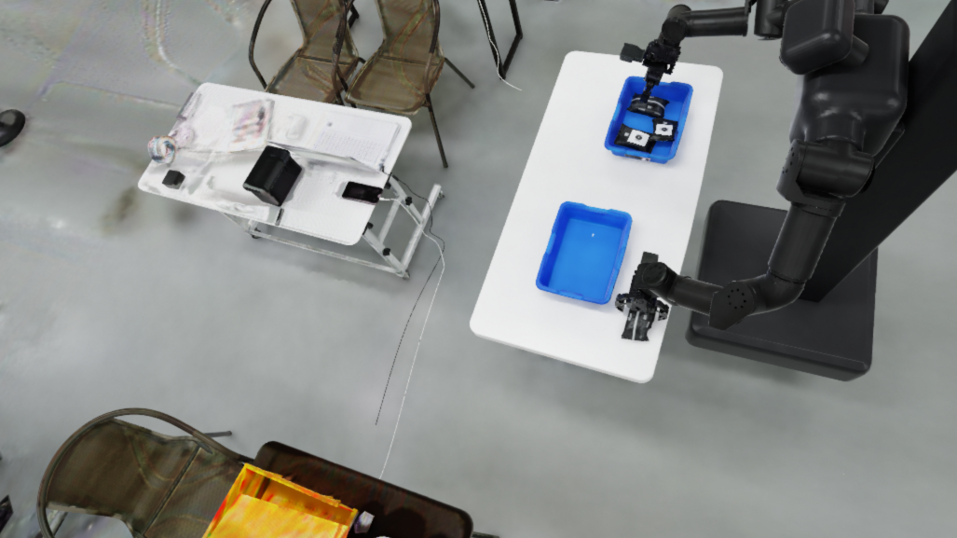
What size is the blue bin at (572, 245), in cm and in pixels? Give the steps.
True size ≈ 24.4 cm
Opposite edges: (548, 241), (622, 261)
Apparent size = √((622 − 548)² + (261 − 241)²) = 77 px
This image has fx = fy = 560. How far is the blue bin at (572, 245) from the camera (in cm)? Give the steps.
Depth = focal length × true size / apparent size = 560 × 24.4 / 77 = 177.5 cm
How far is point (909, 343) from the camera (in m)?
2.248
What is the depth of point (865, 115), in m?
1.068
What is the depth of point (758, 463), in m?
2.182
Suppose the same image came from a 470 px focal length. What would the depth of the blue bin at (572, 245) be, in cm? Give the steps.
Depth = focal length × true size / apparent size = 470 × 24.4 / 77 = 148.9 cm
